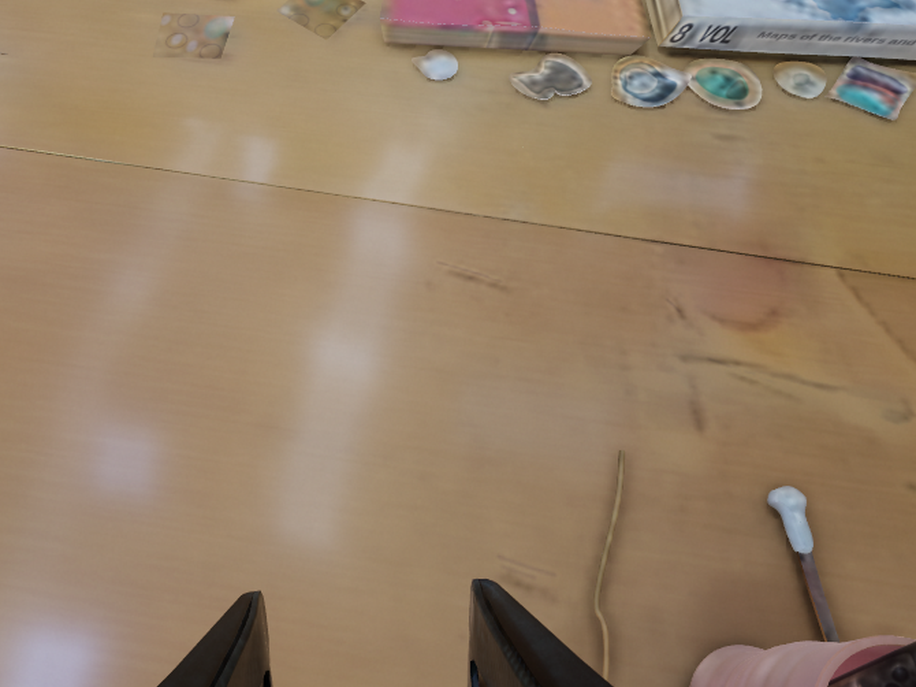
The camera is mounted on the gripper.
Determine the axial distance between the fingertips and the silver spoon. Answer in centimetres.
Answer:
17.2
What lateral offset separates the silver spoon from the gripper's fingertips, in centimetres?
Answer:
24.8 right
